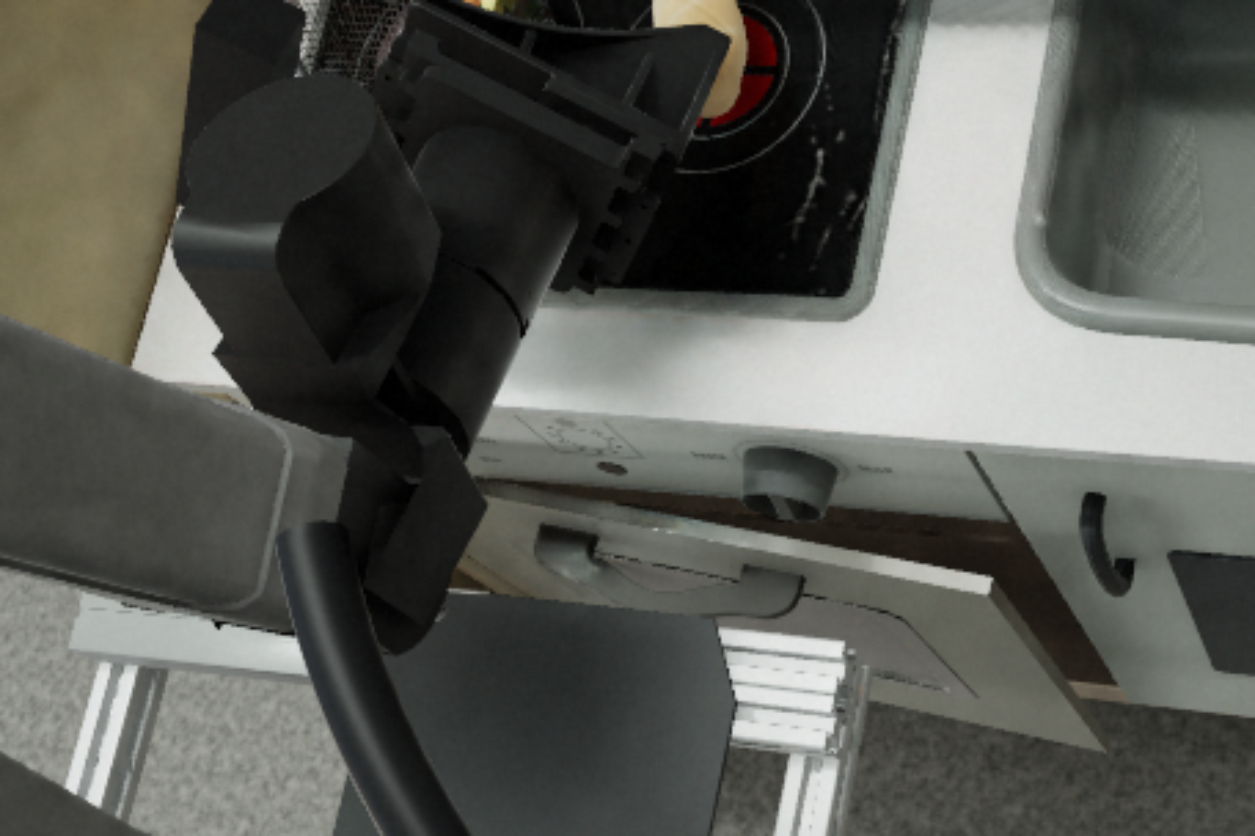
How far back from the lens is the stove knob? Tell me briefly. The stove knob sits about 73.2 centimetres away.
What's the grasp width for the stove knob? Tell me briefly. That'd be about 3.8 centimetres.
